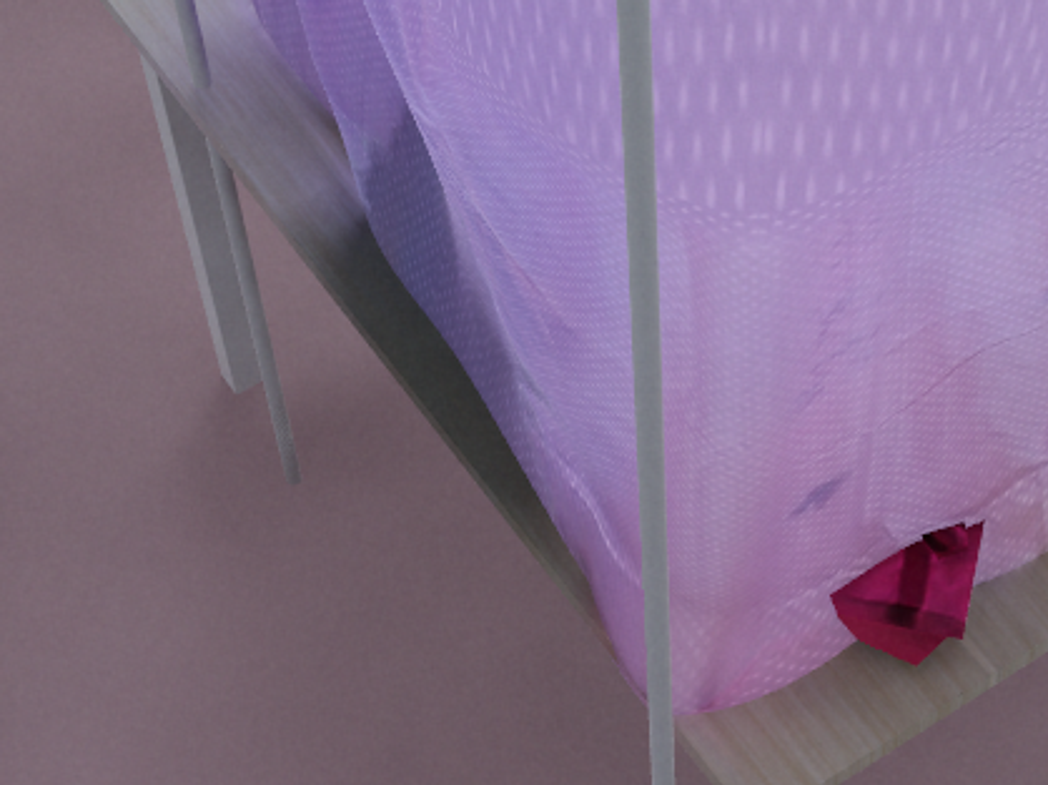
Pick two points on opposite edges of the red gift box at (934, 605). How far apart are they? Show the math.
Real size ~ 9.0 cm
Edges: (900, 552), (956, 639)
Size in the image = sqrt((956 - 900)**2 + (639 - 552)**2) = 103 px
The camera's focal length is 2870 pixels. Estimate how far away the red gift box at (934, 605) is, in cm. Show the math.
Distance = focal length * real size / size in the image = 2870 * 9.0 / 103 = 250.8 cm
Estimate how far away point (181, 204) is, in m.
3.312
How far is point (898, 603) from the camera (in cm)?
245.6
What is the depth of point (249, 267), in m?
3.160
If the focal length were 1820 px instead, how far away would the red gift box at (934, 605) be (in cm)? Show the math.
Distance = focal length * real size / size in the image = 1820 * 9.0 / 103 = 159.0 cm
